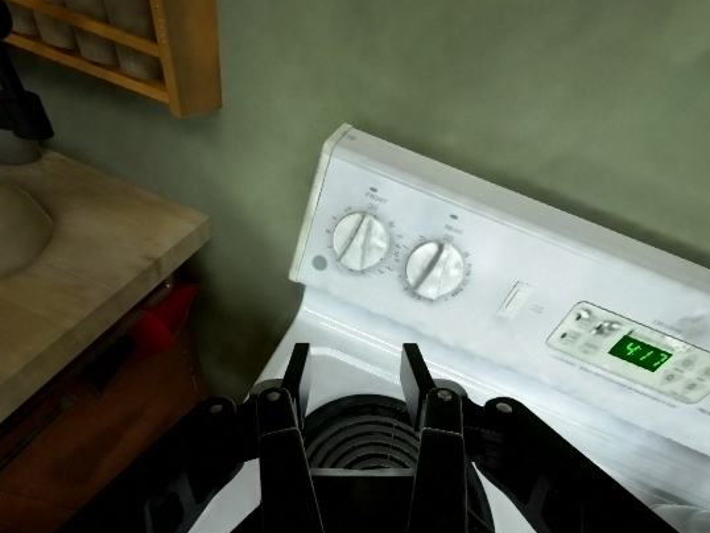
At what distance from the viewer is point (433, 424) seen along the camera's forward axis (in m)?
0.090

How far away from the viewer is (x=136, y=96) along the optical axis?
1.510ft

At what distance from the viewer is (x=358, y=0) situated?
0.332 metres

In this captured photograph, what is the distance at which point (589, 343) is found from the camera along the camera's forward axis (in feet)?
0.926

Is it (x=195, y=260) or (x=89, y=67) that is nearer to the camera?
(x=89, y=67)

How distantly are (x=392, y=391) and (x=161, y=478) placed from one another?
348mm

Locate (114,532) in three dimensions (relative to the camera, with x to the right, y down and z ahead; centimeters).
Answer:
(-5.2, 5.8, 5.7)

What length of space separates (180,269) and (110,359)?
23.0 cm

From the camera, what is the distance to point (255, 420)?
0.319 ft

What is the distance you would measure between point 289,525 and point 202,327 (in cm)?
85.3

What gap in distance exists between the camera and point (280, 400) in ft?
0.324

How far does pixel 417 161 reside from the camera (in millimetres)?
300

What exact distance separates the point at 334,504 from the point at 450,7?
0.383 metres

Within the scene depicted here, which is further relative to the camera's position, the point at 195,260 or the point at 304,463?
the point at 195,260

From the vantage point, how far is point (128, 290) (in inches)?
16.32

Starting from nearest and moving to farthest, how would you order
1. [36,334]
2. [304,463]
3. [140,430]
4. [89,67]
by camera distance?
1. [304,463]
2. [36,334]
3. [89,67]
4. [140,430]

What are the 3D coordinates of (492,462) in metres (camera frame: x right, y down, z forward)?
(0.046, 0.068, 0.097)
